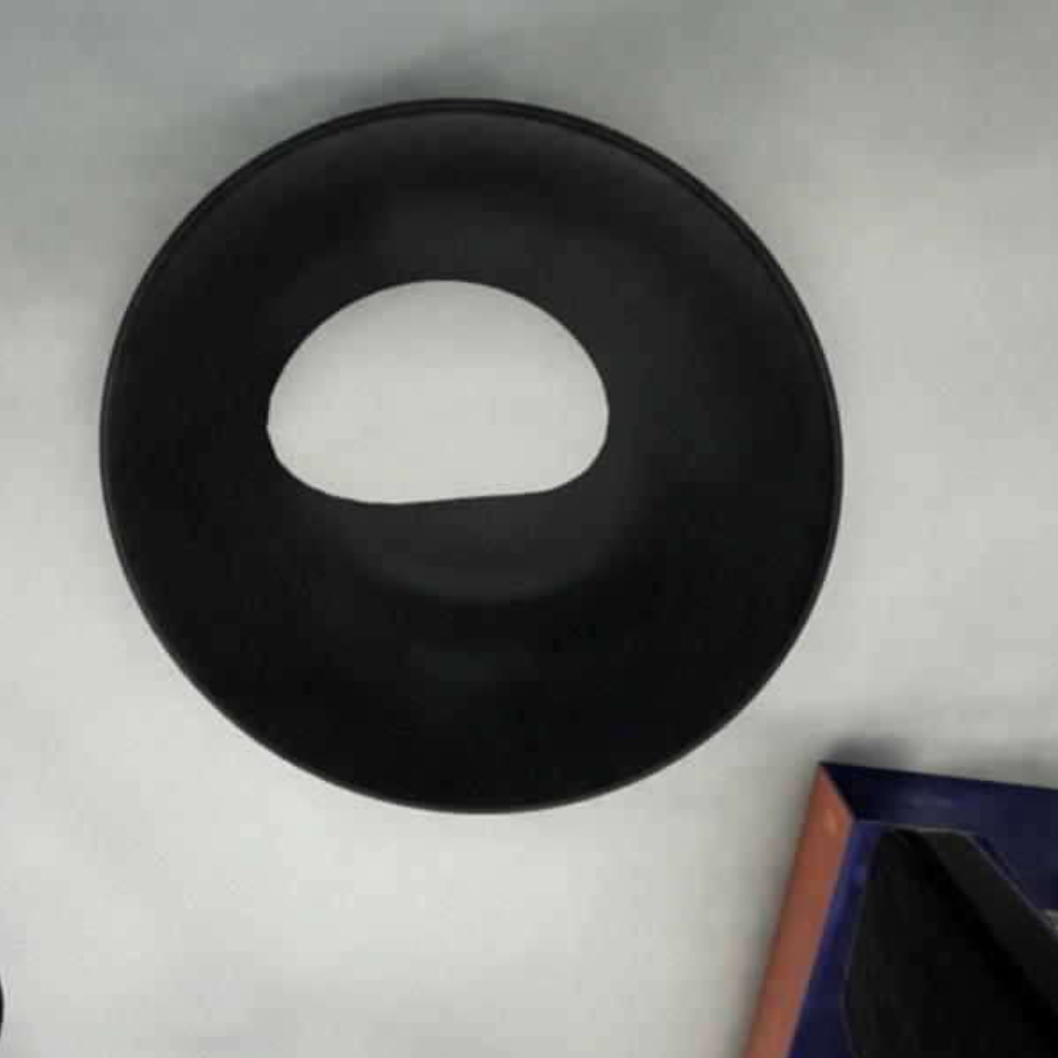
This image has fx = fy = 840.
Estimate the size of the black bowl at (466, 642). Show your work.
Actual size ≈ 17.3 cm
Opposite edges: (100, 456), (842, 456)
Apparent size = 842 − 100 = 742 px
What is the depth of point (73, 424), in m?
0.24
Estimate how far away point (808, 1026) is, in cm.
27.1
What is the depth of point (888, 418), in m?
0.24
